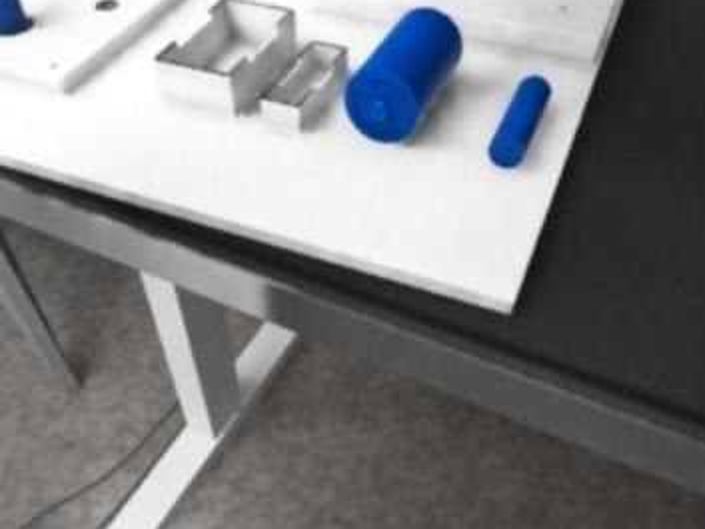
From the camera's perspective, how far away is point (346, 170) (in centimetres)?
28.9

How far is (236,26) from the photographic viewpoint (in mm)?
361

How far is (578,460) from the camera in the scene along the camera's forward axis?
1058mm

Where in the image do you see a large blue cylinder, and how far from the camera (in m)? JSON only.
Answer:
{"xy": [412, 68], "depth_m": 0.286}

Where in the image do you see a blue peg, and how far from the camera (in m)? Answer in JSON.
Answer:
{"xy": [0, 10], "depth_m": 0.344}

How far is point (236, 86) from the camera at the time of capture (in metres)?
0.31

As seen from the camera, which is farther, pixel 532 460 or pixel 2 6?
pixel 532 460

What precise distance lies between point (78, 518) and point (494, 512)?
618mm

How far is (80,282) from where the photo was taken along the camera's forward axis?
51.88 inches

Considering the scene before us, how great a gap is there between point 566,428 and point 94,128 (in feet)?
0.77

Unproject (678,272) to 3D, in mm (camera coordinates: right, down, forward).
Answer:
(118, 4, 257)

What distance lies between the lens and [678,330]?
0.779ft

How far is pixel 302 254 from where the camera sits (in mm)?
262

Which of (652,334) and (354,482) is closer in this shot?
(652,334)

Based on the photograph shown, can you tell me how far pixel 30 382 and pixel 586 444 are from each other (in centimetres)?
112.2

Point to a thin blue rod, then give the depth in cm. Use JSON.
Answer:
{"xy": [510, 132], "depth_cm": 28.3}

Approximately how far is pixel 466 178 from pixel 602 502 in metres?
0.88

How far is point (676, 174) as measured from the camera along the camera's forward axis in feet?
0.98

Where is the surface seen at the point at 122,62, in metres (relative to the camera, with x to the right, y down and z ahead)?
(-0.115, -0.099, 0.350)

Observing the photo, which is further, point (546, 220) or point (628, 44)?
point (628, 44)
